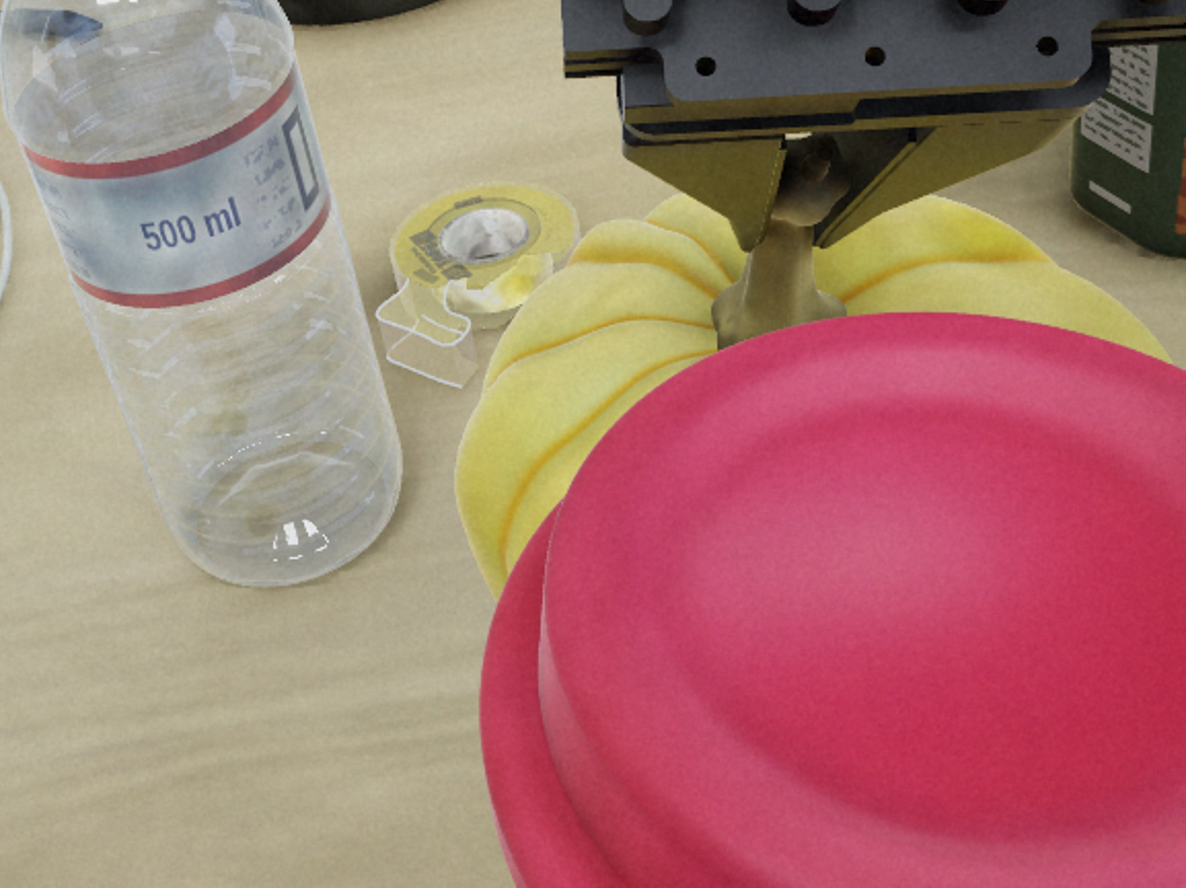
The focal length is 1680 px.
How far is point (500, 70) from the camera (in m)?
0.614
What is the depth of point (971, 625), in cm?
15.7
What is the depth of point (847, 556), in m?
0.165
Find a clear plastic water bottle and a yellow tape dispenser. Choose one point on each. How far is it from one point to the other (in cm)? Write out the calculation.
Clear plastic water bottle: pixel (270, 463), depth ≈ 39.6 cm
Yellow tape dispenser: pixel (432, 253), depth ≈ 49.8 cm
Offset across the image ≈ 6.6 cm
Depth offset = 49.8 - 39.6 = 10.2 cm
Straight-line distance = √(offset across the image² + depth offset²) = √(6.6² + 10.2²) = 12.1 cm
